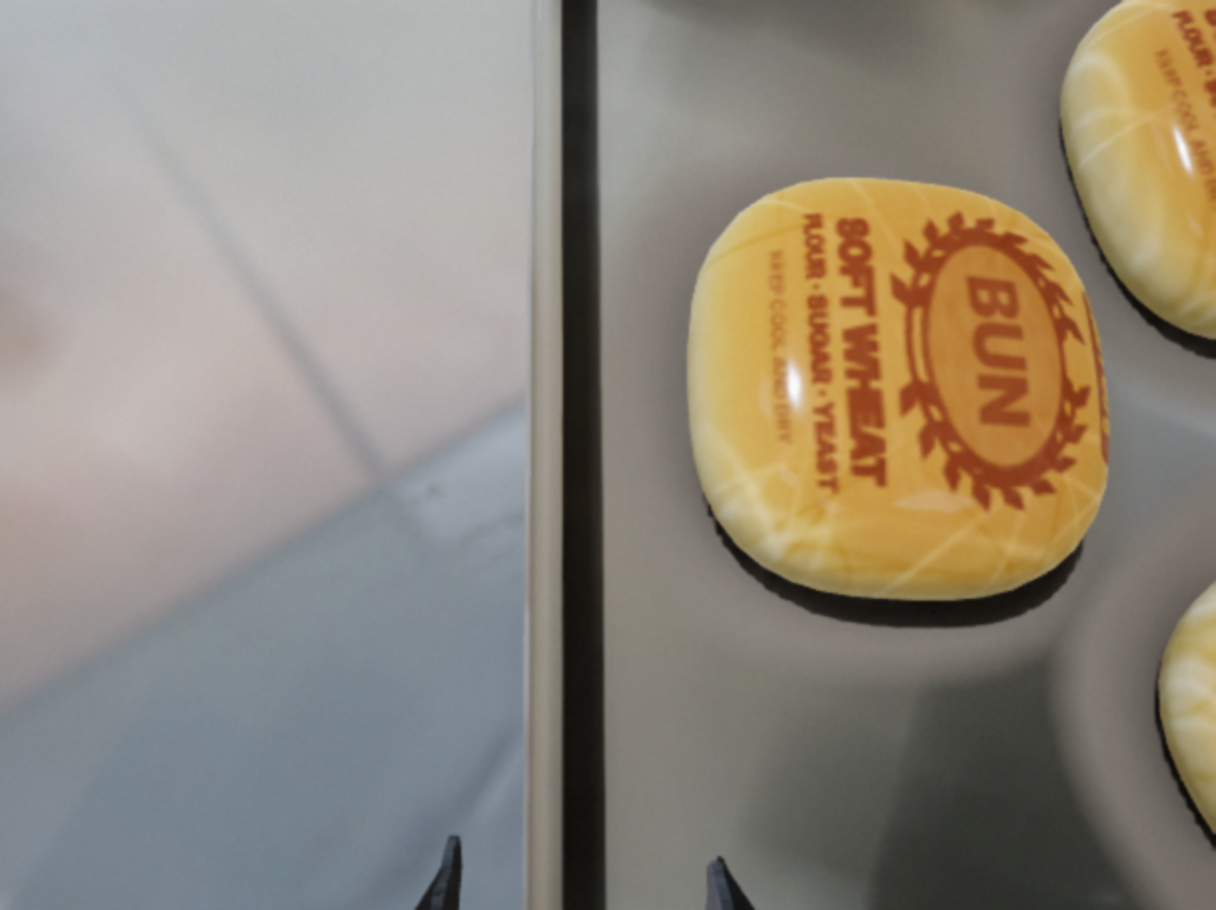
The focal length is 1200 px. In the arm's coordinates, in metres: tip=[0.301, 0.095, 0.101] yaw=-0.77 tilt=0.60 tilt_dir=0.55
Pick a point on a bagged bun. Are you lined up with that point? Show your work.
Bagged bun: at (865, 352)
Spot straight below the gripper: (545, 856)
Gap right in the picture ~ 0.069 m
Gap up in the picture ~ 0.097 m
Picture right, in the arm's axes = (cos(yaw), sin(yaw)) = (cos(-0.77), sin(-0.77)) = (0.718, -0.696)
Picture up, in the arm's axes = (-sin(yaw), cos(yaw)) = (0.696, 0.718)
Move = gap right * picture right + gap up * picture up = 0.069 * (0.718, -0.696) + 0.097 * (0.696, 0.718) = (0.117, 0.022) m
Goal = tip + move = (0.301, 0.095) + (0.117, 0.022) = (0.418, 0.117) m
Length of the move = sqrt(0.117**2 + 0.022**2) = 0.119 m
Lined up (within 0.02 m)? 0.119 >= 0.02, so no
